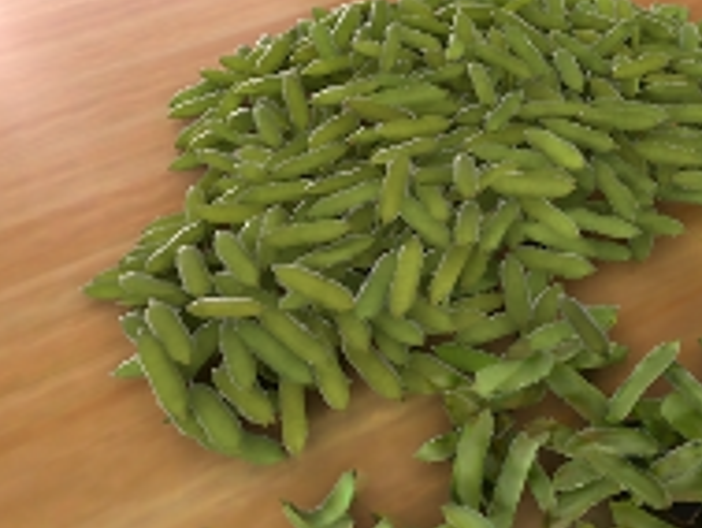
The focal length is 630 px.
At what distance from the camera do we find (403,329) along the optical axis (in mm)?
295

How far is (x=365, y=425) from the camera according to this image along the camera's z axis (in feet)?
0.961

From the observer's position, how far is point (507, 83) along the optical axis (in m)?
0.404

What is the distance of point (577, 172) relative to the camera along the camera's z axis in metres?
0.338

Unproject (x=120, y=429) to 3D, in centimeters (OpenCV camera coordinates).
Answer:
(-9.9, 8.2, 32.8)

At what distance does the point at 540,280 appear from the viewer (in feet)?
1.025

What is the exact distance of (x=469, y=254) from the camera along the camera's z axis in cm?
32.4

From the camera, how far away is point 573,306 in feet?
0.825

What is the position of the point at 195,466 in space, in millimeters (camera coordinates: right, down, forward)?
(-63, 94, 303)

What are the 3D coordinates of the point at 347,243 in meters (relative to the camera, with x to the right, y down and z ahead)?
(0.006, -0.007, 0.331)

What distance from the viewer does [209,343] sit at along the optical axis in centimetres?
32.0

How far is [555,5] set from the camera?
0.454m
